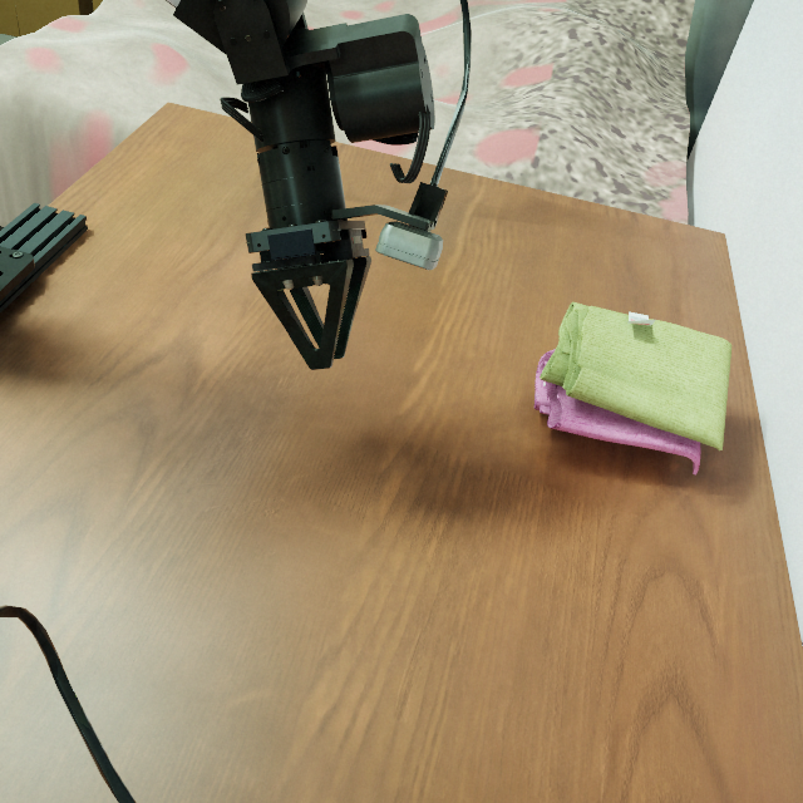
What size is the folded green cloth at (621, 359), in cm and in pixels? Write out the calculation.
Real size ≈ 15.7 cm
Edges: (558, 337), (727, 396)
Size in the image = √((727 - 558)² + (396 - 337)²) = 179 px
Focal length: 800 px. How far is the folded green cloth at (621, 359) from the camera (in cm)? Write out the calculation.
Depth = focal length · real size / size in the image = 800 · 15.7 / 179 = 70.2 cm
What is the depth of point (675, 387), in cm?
69.9
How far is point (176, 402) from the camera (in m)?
0.701
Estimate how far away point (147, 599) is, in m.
0.557
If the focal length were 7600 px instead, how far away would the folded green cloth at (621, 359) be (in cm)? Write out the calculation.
Depth = focal length · real size / size in the image = 7600 · 15.7 / 179 = 666.6 cm
